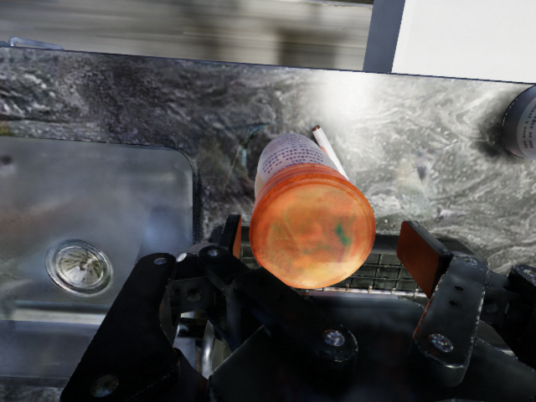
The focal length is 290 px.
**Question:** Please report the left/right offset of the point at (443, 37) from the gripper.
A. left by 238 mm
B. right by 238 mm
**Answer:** B

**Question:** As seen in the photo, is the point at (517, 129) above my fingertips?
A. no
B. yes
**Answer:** B

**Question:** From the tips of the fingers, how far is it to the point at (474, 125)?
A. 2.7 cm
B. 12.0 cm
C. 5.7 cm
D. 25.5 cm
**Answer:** D

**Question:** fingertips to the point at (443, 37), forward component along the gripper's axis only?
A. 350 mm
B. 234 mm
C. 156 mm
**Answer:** A

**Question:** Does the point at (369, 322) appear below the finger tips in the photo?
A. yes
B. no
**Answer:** A

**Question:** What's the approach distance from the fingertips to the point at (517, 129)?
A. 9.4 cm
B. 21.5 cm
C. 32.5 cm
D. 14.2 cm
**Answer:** D

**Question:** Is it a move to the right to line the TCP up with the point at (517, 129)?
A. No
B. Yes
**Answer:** B

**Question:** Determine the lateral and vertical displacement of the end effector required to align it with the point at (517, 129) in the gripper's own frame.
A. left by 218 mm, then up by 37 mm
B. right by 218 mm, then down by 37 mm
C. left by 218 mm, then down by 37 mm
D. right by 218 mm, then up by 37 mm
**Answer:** D

